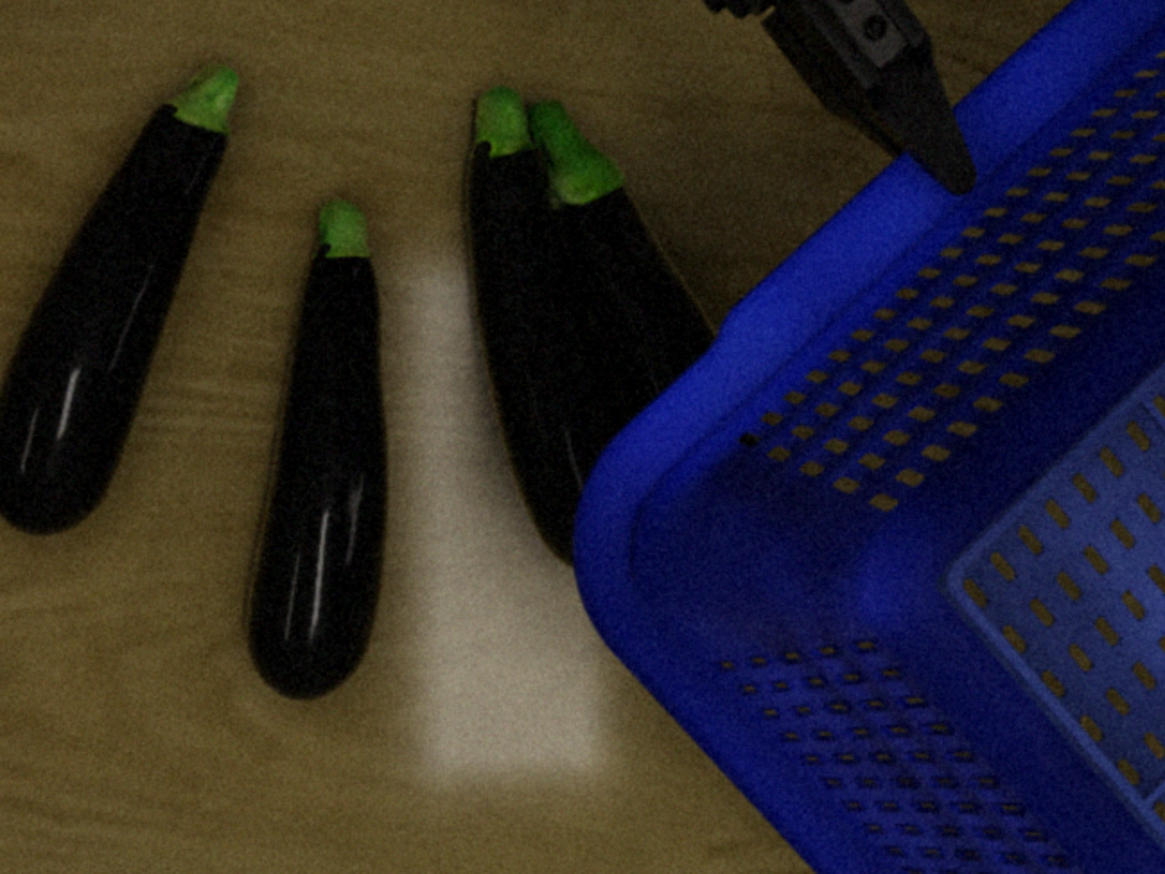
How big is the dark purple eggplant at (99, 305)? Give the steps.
Actual span ≈ 14.4 cm
Opposite edges: (23, 534), (169, 100)
Span in pixels = √((169 − 23)² + (534 − 100)²) = 458 px
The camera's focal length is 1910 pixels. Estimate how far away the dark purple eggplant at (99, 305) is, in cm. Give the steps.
Depth = focal length × actual span / span in pixels = 1910 × 14.4 / 458 = 60.1 cm
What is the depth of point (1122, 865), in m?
0.373
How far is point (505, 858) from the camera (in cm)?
68.3
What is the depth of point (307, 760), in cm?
66.3
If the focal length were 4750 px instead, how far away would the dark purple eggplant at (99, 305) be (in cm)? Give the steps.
Depth = focal length × actual span / span in pixels = 4750 × 14.4 / 458 = 149.3 cm
